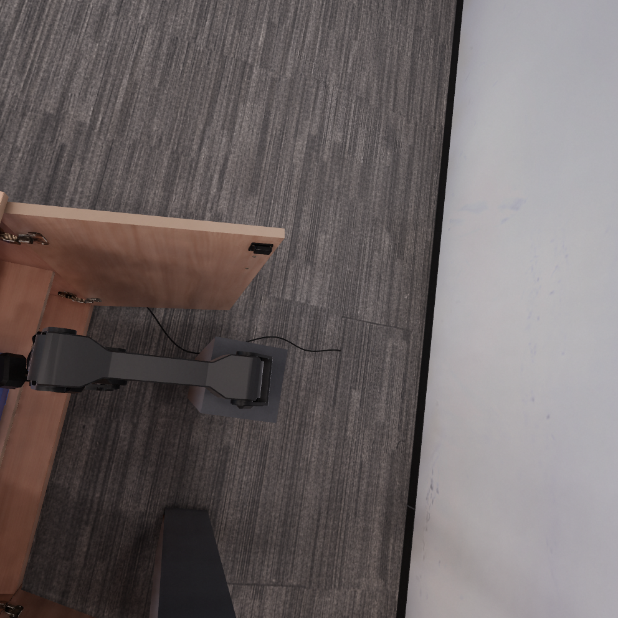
Compared with the point at (357, 534), is the cabinet door at pixel (109, 272) farther from the camera?
Answer: No.
depth of the point at (68, 169) relative to the point at (65, 232), how much more
Answer: 0.77 m.
If you measured from the camera, would the point at (473, 95) or the point at (555, 470) be closer?
Answer: The point at (555, 470).
